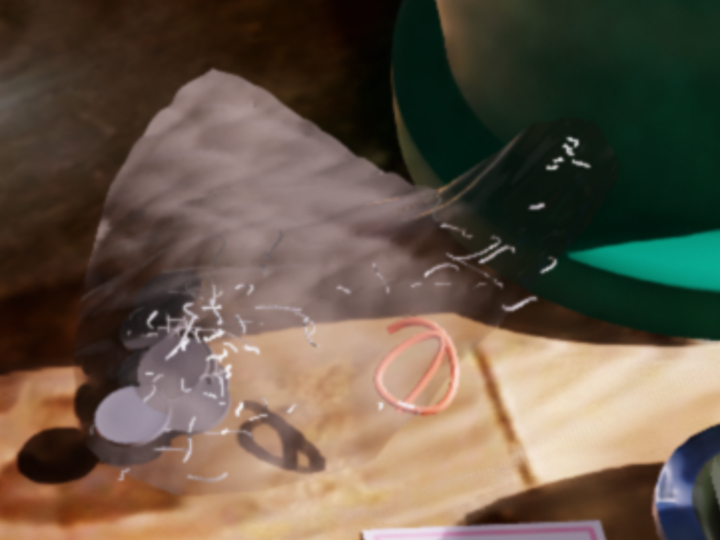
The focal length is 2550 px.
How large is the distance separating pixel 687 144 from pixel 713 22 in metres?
0.061

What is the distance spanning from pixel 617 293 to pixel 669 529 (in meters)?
0.131

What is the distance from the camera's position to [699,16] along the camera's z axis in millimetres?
727

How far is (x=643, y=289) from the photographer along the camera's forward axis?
0.806 meters

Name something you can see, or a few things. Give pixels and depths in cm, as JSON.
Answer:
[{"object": "clear plastic bag", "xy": [194, 323], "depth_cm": 80.6}]

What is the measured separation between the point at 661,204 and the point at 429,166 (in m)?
0.088

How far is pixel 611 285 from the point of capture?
2.660 ft

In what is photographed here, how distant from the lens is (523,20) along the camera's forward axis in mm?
773

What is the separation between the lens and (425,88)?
2.872 feet

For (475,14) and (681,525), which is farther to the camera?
(475,14)

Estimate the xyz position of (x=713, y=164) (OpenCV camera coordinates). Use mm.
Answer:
(108, -32, 785)

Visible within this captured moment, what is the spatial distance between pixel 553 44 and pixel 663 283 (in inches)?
3.39

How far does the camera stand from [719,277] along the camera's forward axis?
31.37 inches

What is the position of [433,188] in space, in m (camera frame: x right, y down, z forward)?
(0.025, -0.027, 0.858)

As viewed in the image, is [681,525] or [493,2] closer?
[681,525]

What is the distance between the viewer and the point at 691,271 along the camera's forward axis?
0.800 meters

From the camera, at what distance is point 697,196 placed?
0.797 meters

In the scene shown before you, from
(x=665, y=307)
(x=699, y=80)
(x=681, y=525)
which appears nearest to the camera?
(x=681, y=525)
